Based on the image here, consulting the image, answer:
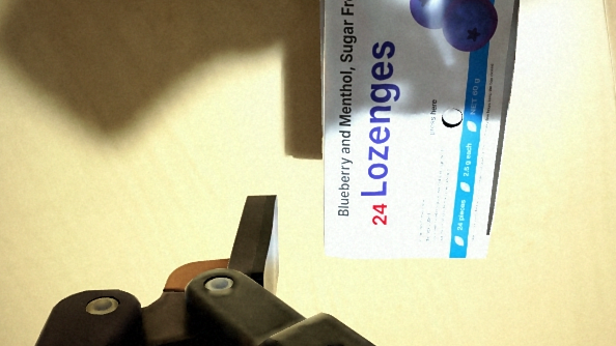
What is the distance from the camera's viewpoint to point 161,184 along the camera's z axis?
1.142ft

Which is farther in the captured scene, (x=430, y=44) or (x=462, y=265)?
(x=462, y=265)

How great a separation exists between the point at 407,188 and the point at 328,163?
3.1cm

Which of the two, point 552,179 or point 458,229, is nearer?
point 458,229

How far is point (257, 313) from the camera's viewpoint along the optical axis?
10.5 cm

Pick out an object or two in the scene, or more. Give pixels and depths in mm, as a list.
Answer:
- small white box (428, 46): 223 mm

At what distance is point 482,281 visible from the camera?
368 millimetres

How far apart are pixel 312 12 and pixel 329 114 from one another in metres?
0.091

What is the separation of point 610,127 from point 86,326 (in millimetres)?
297

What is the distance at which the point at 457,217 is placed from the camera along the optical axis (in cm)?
25.0

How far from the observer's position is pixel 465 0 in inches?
8.56

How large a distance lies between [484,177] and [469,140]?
0.056 ft

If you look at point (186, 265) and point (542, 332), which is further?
point (542, 332)

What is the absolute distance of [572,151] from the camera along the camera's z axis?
0.335 m

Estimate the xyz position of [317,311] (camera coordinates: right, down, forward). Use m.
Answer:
(0.006, 0.079, 0.378)

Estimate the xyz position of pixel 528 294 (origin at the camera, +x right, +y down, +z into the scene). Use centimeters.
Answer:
(12.5, 6.9, 37.0)

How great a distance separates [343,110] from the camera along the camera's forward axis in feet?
0.771

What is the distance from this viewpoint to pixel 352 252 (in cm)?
25.7
